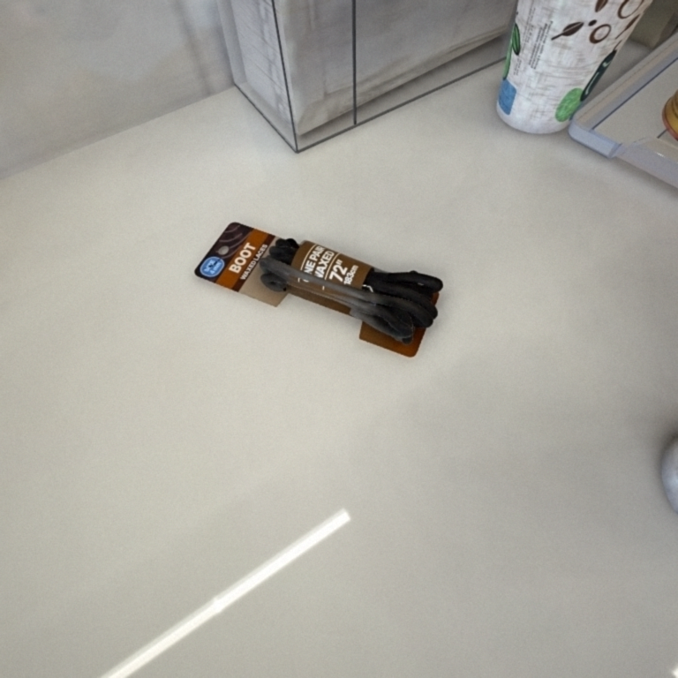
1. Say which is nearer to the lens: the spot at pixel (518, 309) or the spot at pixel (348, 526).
the spot at pixel (348, 526)
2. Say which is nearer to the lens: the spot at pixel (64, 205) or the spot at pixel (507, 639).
the spot at pixel (507, 639)
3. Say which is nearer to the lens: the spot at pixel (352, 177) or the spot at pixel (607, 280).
the spot at pixel (607, 280)
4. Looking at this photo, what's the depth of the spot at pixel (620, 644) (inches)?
6.0 inches
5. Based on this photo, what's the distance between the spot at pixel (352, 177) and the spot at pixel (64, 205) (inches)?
8.3 inches
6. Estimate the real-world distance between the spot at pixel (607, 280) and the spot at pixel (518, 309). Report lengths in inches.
2.4 inches
